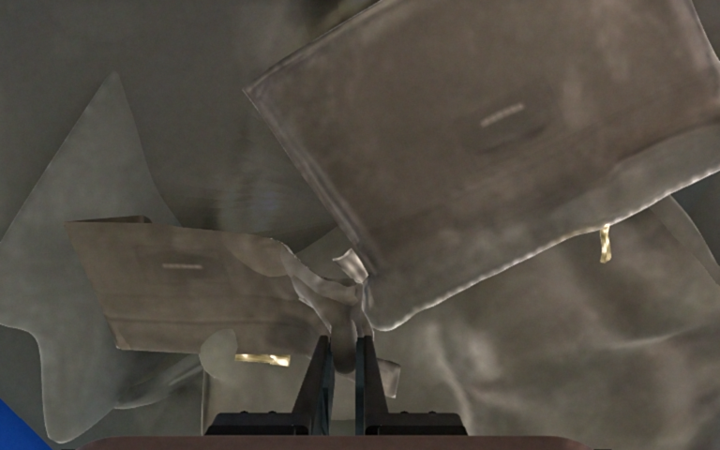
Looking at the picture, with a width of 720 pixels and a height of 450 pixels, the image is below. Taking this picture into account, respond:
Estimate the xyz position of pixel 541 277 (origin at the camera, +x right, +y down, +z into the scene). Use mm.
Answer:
(99, 29, 253)

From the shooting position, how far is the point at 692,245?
24.2 centimetres

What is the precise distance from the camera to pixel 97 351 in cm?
27.4

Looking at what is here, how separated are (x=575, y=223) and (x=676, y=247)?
0.06 m

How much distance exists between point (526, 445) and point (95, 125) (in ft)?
0.84

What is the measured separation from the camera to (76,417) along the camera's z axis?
0.28m

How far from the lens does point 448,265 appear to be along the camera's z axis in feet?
0.78

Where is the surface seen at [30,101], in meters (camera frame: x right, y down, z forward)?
(-0.185, -0.069, 0.260)

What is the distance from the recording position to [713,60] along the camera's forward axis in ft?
0.69

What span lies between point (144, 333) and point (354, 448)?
0.19 metres

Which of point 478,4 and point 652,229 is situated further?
point 652,229

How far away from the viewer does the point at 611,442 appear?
0.885 ft

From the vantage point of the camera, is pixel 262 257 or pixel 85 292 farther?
pixel 85 292

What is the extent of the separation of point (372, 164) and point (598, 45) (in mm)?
114

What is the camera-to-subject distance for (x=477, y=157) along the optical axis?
22.4 centimetres

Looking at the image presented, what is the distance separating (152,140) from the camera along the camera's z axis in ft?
0.87

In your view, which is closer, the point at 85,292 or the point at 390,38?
the point at 390,38

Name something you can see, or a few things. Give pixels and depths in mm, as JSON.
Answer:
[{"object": "brown fabric panel", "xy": [168, 296], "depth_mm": 241}]
